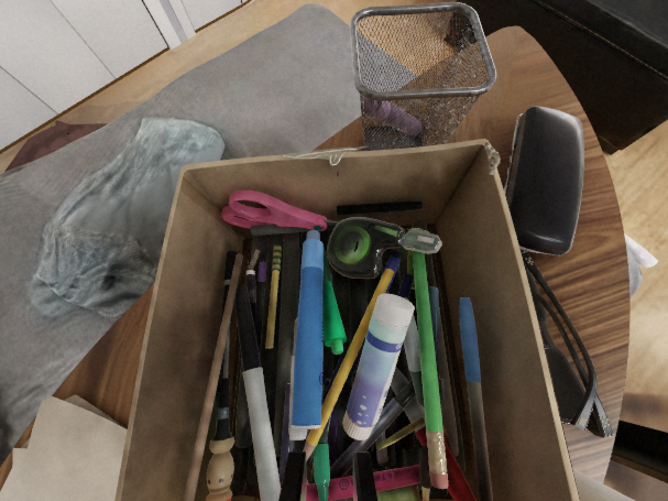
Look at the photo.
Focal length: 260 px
The side of the gripper that the blue highlighter near (304, 390) is on is the left.
In this image, the black sunglasses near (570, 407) sit on the gripper's right.
In its own frame, the gripper should go toward the black glasses case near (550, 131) by 0.209 metres to the right and 0.190 metres up.
To line the gripper up with the mesh pencil cup near (393, 10), it should move 0.049 metres to the right and 0.271 metres up.
To center the spot at (522, 301) on the tool axis, the gripper moves 0.101 metres to the right and 0.062 metres up.
Looking down the gripper's axis, the fingertips are behind the writing utensil near (478, 425) by 0.043 metres.
Depth aside, aligning with the spot at (248, 159) needs a move of 0.055 metres to the left and 0.145 metres up.
